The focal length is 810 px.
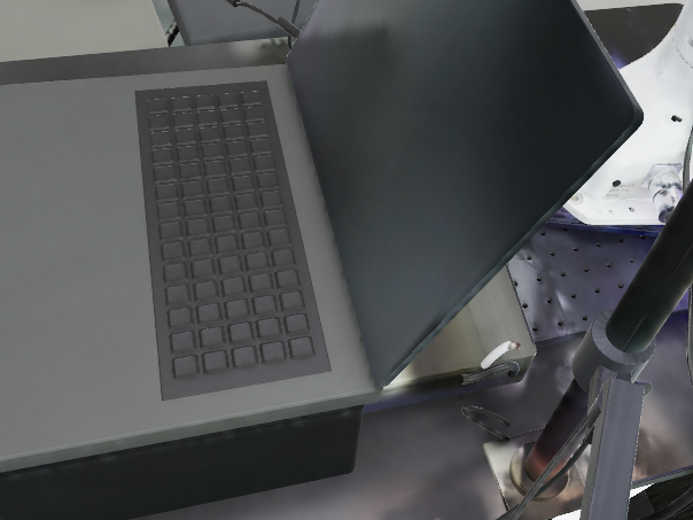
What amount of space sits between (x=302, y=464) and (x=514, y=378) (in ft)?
0.66

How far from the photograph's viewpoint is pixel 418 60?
0.53m

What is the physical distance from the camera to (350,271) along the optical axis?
22.83 inches

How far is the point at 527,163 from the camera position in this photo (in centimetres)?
42.8

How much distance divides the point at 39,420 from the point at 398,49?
332 mm

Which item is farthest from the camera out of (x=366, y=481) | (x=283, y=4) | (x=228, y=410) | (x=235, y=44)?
(x=283, y=4)

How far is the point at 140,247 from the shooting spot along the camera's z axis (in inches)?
23.56

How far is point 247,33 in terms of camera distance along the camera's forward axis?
144.1 centimetres

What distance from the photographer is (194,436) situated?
536 mm

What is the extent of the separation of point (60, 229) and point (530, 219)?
1.160 ft

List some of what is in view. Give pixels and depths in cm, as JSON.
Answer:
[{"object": "laptop", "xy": [96, 301], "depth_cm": 57.0}]

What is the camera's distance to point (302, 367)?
1.791 ft

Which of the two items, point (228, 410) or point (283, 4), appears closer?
point (228, 410)

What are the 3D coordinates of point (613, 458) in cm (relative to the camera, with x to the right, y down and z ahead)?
(14.1, 10.5, 41.6)

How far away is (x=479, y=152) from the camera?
1.527 ft

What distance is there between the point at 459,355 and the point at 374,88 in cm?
22.8

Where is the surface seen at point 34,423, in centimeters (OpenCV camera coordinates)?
(-18.9, 10.0, 51.7)

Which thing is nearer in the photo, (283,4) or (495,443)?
(495,443)
